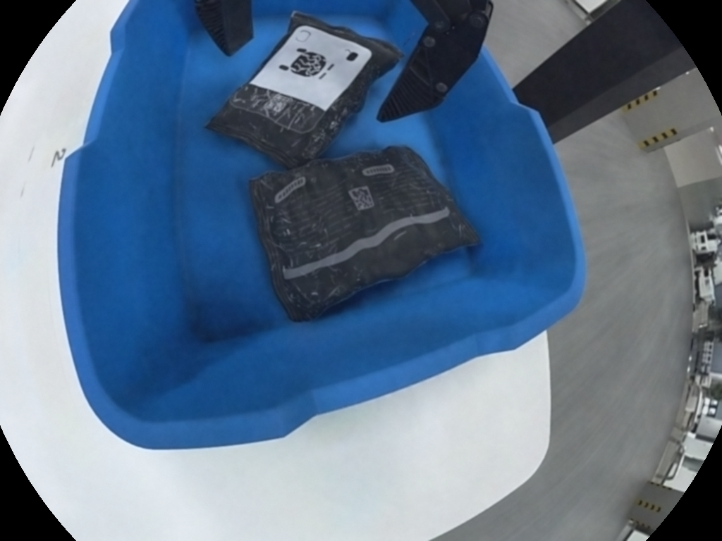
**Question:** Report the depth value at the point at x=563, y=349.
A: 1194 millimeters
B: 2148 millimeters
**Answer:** A

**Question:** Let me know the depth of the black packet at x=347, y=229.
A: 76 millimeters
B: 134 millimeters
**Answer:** B

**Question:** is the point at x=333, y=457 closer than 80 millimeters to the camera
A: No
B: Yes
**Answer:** A

